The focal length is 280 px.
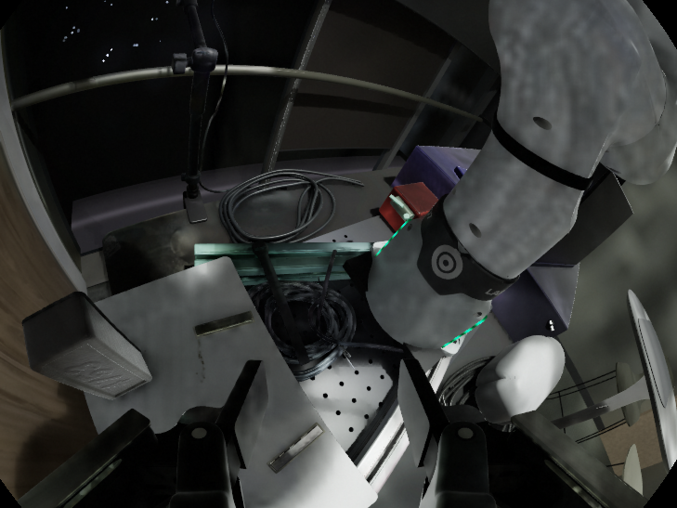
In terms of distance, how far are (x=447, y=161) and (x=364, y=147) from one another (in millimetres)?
1237

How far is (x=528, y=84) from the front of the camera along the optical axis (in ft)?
0.384

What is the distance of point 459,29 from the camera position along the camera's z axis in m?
1.006

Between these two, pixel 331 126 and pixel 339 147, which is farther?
pixel 339 147

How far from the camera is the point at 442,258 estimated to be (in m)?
0.239

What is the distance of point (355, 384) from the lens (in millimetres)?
306

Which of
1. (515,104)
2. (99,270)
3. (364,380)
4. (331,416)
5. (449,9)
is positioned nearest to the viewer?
(515,104)

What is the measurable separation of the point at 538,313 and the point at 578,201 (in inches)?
14.49

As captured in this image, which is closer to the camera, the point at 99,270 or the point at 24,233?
the point at 24,233

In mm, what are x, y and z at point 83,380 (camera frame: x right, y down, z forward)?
(-166, 83, 111)

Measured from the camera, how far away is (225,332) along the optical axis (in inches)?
9.48

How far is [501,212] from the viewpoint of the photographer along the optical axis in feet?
0.614

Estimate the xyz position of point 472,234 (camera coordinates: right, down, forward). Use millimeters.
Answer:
(112, -16, 214)

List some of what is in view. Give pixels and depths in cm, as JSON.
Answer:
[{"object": "grey rectangular block", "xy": [85, 359], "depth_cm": 10.3}, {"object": "rounded white shell", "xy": [523, 365], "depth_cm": 30.9}, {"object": "dark cable coil", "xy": [456, 388], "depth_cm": 35.3}]

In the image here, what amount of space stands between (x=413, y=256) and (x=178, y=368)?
25.3cm

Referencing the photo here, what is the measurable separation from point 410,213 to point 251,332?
242 mm

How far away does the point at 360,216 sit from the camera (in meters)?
0.510

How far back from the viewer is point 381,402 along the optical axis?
0.304 meters
